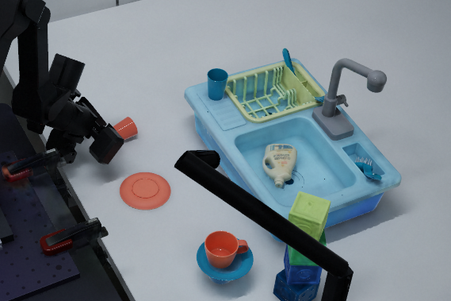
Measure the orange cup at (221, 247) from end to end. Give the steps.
Actual span ≈ 6.1 cm
Opposite edges: (207, 258), (235, 237)
Span in the image = sqrt((235 - 207)^2 + (258 - 237)^2) = 35 px
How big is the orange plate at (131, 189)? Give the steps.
Actual span ≈ 9.8 cm
Opposite edges: (119, 191), (171, 191)
Span in the image = 171 - 119 = 52 px
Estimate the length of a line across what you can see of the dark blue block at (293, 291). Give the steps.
Actual span ≈ 7.3 cm
Opposite edges: (274, 287), (314, 297)
Span in the image = sqrt((314 - 274)^2 + (297 - 287)^2) = 41 px
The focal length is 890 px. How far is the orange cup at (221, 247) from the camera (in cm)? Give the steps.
Distance = focal length * actual span / span in the image = 890 * 6.1 / 35 = 155.1 cm
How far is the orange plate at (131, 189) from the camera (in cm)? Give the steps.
Distance = focal length * actual span / span in the image = 890 * 9.8 / 52 = 167.7 cm
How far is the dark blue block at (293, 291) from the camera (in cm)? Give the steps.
Distance = focal length * actual span / span in the image = 890 * 7.3 / 41 = 158.5 cm
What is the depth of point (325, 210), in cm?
140.8
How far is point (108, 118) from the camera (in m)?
1.85
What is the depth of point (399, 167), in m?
1.79
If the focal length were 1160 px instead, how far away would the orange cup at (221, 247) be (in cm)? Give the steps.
Distance = focal length * actual span / span in the image = 1160 * 6.1 / 35 = 202.2 cm
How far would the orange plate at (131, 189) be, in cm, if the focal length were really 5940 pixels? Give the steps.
Distance = focal length * actual span / span in the image = 5940 * 9.8 / 52 = 1119.5 cm
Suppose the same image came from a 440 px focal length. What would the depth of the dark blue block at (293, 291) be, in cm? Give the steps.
Distance = focal length * actual span / span in the image = 440 * 7.3 / 41 = 78.3 cm
